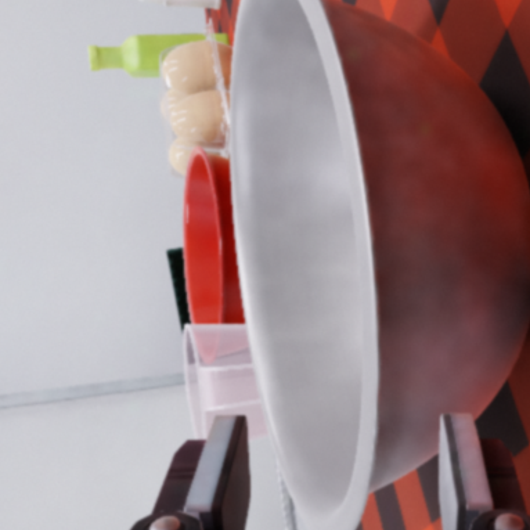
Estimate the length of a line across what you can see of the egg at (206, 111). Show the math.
Physical span: about 3.8 cm
Opposite edges: (203, 91), (212, 140)
Apparent span = sqrt((212 - 203)^2 + (140 - 91)^2) = 50 px
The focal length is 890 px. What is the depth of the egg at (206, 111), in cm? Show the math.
Depth = focal length * physical span / apparent span = 890 * 3.8 / 50 = 67.6 cm
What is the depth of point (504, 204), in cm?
25.9
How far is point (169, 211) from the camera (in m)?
1.56
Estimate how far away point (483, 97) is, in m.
0.28
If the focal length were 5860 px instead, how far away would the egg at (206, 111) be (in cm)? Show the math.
Depth = focal length * physical span / apparent span = 5860 * 3.8 / 50 = 445.4 cm
